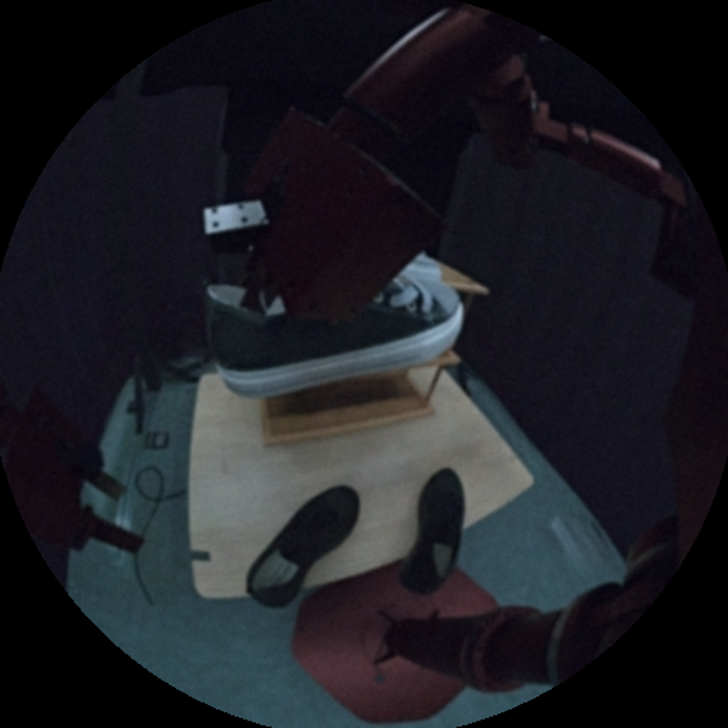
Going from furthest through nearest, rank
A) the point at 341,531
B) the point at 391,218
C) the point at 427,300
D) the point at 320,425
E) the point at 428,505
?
the point at 320,425 → the point at 428,505 → the point at 341,531 → the point at 427,300 → the point at 391,218

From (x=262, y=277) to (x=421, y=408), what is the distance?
2.102 ft

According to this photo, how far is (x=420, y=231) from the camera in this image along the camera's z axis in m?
0.097

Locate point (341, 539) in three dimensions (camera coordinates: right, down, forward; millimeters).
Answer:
(-38, 305, 377)

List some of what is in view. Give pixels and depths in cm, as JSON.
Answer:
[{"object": "black sneaker", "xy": [326, 525], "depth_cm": 34.7}]

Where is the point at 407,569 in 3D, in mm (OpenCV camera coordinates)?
(73, 345, 334)

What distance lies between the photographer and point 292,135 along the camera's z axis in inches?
4.31

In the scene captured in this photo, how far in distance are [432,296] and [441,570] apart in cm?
44.9

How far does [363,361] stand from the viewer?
20.2 cm

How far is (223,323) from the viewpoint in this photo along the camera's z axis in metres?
0.149

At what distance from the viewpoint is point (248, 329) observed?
0.155 metres

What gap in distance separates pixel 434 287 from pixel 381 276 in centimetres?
14.6

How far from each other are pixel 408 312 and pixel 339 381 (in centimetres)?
55.7

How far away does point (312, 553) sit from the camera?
30.1 cm

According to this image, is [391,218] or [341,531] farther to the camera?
[341,531]

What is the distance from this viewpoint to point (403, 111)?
0.078 meters

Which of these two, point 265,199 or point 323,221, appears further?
point 265,199

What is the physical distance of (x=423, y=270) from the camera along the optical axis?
38.9 cm
